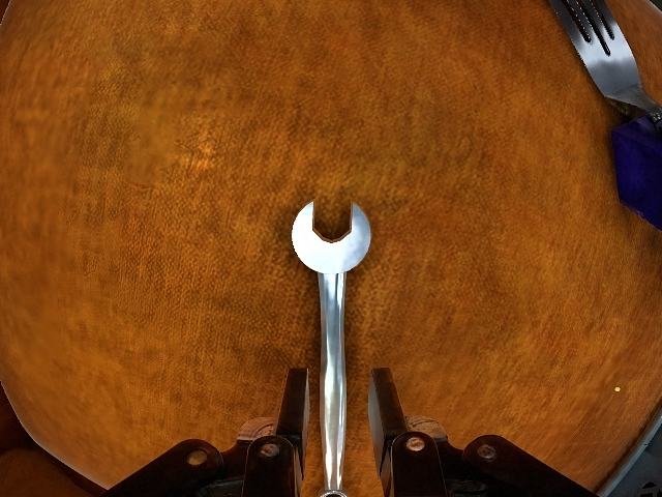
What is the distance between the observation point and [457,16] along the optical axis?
104mm

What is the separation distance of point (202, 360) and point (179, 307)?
2.7 cm

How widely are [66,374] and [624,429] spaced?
14.77 inches

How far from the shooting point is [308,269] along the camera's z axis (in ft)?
0.408

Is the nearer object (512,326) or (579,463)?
(512,326)

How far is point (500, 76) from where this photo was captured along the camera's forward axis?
0.108 m

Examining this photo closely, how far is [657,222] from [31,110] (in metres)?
0.301

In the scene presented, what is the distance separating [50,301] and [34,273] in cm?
1.8

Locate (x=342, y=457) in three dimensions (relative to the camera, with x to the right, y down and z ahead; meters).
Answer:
(0.006, 0.102, 0.140)

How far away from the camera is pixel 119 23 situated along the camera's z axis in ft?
0.331

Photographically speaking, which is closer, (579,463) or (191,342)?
(191,342)

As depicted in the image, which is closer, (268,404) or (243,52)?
(243,52)

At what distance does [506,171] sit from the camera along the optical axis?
11.6 cm

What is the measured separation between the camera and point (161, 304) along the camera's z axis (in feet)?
0.420

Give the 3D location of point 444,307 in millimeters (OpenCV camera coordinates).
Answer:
(46, 24, 127)

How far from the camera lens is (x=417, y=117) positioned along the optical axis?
4.44 inches

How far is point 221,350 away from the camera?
13.2 centimetres
